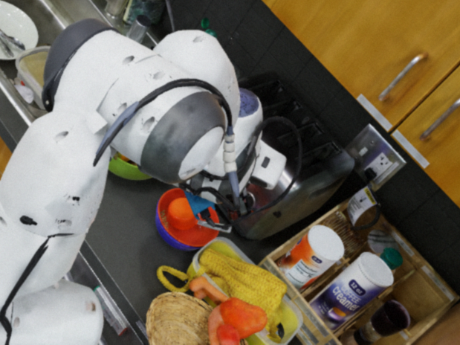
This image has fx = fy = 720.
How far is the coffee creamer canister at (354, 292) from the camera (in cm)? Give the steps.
Physical size ≈ 7.5 cm
Edge pixels: (339, 274), (365, 305)
Size in the image = √((365 − 339)² + (305 − 274)²) = 40 px
Distance from the camera = focal length × physical size ÷ size in the image = 720 × 7.5 ÷ 40 = 135.0 cm
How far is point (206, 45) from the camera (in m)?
0.812
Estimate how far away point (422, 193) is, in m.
1.525
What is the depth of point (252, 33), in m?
1.740
